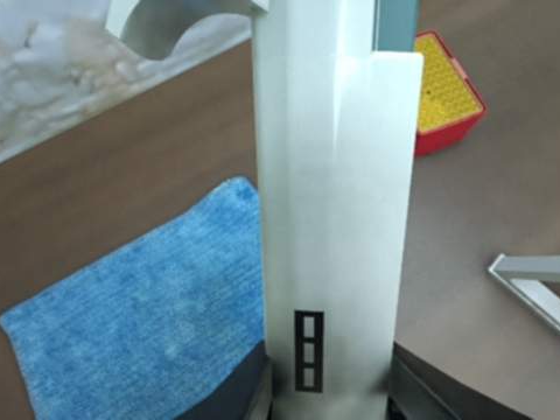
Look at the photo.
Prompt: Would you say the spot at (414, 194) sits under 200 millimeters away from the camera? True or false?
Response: False.

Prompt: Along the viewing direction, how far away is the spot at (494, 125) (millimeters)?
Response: The camera is 427 millimeters from the spot at (494, 125).

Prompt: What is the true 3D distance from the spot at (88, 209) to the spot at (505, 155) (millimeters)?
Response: I'd say 500 millimeters.

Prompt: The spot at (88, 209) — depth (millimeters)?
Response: I'd say 412 millimeters.

